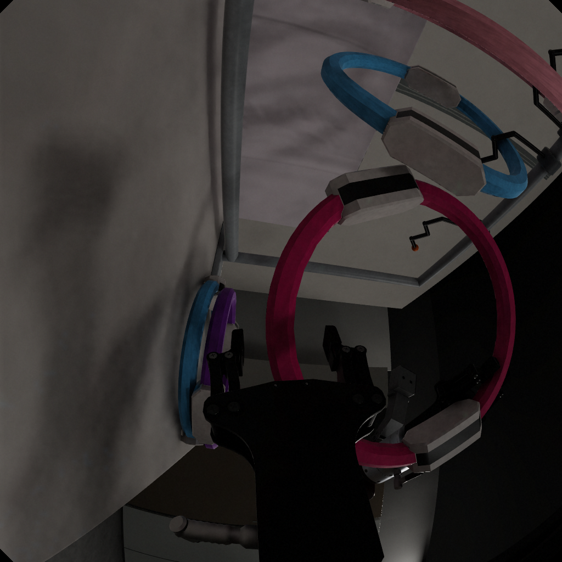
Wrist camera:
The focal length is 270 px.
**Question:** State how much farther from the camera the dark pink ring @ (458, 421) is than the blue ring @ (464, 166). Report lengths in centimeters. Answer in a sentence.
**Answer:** The dark pink ring @ (458, 421) is 3.2 centimeters farther back.

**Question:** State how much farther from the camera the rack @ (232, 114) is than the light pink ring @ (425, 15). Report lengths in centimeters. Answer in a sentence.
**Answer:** The rack @ (232, 114) is 17.1 centimeters farther back.

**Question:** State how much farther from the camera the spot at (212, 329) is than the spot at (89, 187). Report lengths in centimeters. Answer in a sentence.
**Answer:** The spot at (212, 329) is 22.3 centimeters farther back.

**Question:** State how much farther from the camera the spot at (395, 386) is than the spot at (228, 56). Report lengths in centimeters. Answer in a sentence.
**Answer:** The spot at (395, 386) is 16.7 centimeters farther back.

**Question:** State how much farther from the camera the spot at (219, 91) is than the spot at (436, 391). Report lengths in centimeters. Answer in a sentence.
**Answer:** The spot at (219, 91) is 6.0 centimeters farther back.

